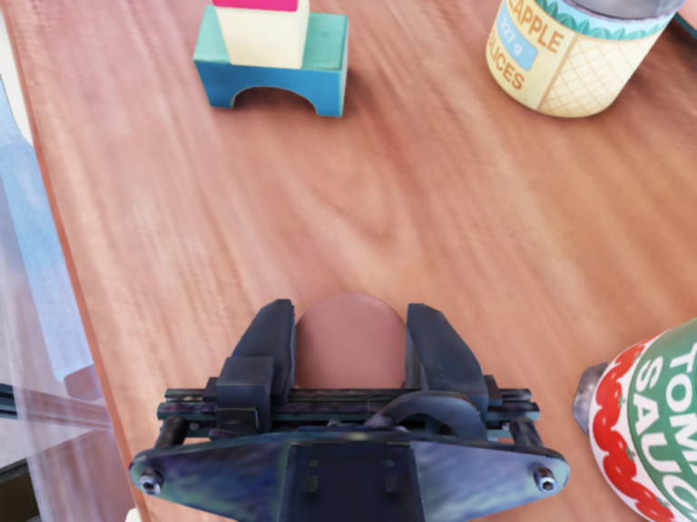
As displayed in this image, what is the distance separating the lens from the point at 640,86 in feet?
0.808

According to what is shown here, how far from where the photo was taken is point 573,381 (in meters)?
0.196

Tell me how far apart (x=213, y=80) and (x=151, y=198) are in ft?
0.186

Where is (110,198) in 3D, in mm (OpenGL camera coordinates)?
(-102, 27, -222)

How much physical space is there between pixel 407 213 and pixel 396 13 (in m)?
0.112

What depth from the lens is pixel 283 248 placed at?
0.214 meters

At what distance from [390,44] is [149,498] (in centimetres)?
22.1

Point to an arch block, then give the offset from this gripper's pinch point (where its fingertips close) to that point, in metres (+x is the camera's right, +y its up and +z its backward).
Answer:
(322, 56), offset (-0.011, 0.108, -0.030)

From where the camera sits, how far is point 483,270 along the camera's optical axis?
212 mm

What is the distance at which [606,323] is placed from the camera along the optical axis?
0.205 meters

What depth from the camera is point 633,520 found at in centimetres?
18.0

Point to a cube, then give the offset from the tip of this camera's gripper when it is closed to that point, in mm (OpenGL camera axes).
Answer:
[270,29], offset (-29, 110, -8)

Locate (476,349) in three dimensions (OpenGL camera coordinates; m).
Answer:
(0.049, -0.034, -0.200)

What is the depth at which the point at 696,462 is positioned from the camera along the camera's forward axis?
5.28 inches

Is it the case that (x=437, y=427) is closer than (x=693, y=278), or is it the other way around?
(x=437, y=427)

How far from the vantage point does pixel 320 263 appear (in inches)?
8.36

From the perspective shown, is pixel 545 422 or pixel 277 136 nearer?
pixel 545 422

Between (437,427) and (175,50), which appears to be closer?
(437,427)

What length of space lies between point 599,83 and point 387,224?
10.6 centimetres
